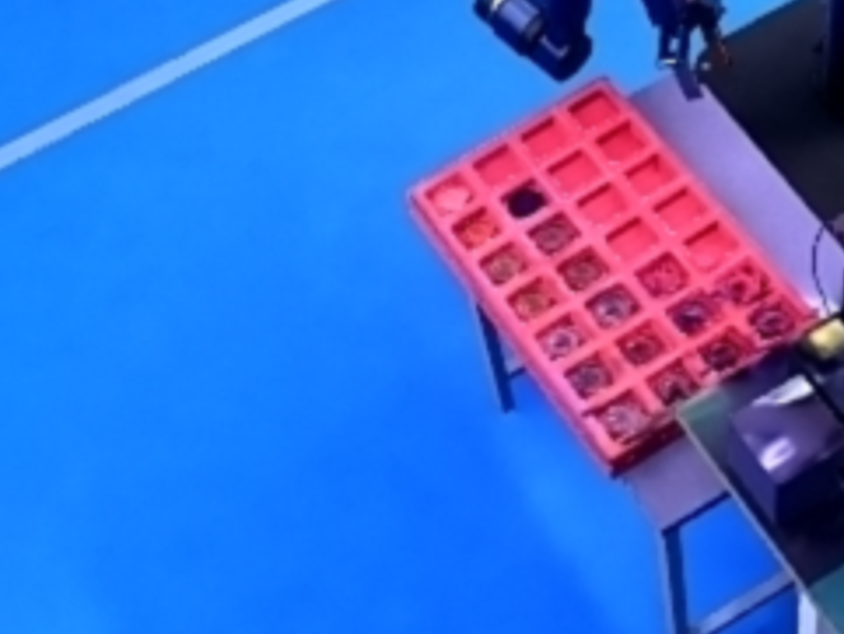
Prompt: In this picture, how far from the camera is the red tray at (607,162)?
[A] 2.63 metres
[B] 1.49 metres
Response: A

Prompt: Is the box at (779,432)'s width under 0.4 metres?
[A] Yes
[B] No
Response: A

